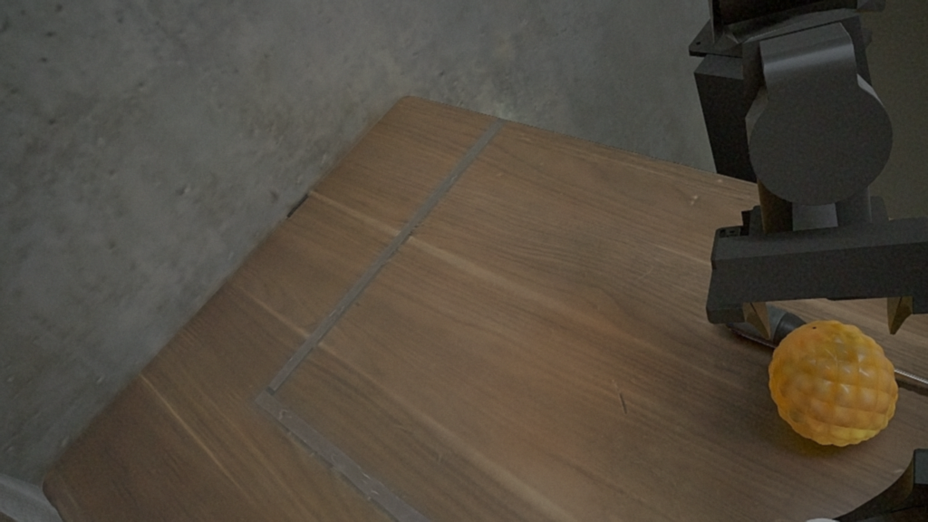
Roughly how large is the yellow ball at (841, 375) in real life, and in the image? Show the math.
Real size ~ 8.7 cm
Endpoints: (791, 425), (875, 342)
Apparent size = sqrt((875 - 791)**2 + (425 - 342)**2) = 118 px
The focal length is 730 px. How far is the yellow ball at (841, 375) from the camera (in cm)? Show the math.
Depth = focal length * real size / apparent size = 730 * 8.7 / 118 = 53.8 cm
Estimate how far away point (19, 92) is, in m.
0.793
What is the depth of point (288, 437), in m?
0.810
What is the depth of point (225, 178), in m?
0.985
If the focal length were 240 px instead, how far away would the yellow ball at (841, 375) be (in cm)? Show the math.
Depth = focal length * real size / apparent size = 240 * 8.7 / 118 = 17.7 cm
